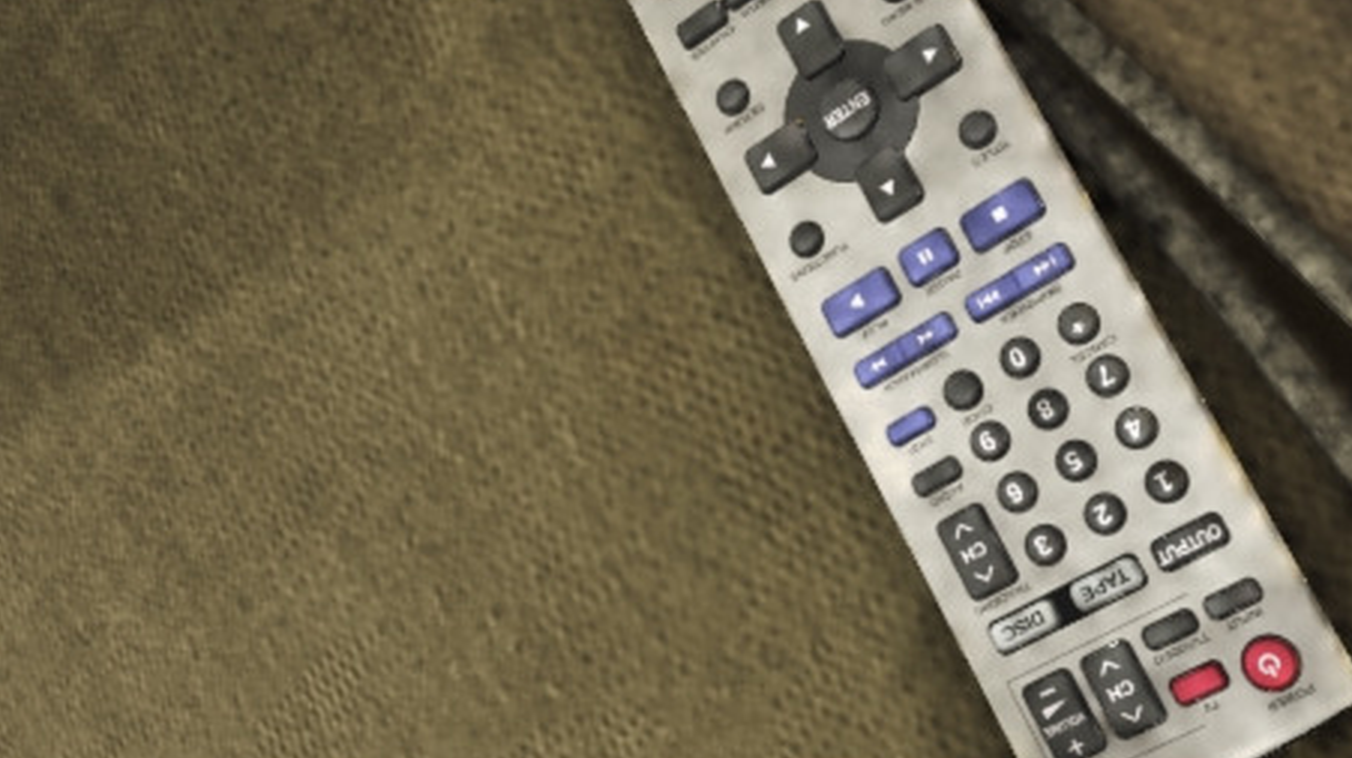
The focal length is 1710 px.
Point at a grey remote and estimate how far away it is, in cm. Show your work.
Pixel: (987, 402)
Endpoints: (809, 354), (1087, 195)
Size in pixels = sqrt((1087 - 809)^2 + (354 - 195)^2) = 320 px
Real size ≈ 5.0 cm
Distance = focal length * real size / size in pixels = 1710 * 5.0 / 320 = 26.7 cm
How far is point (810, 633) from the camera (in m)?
0.286
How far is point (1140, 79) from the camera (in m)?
0.266
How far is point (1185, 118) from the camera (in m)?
0.262
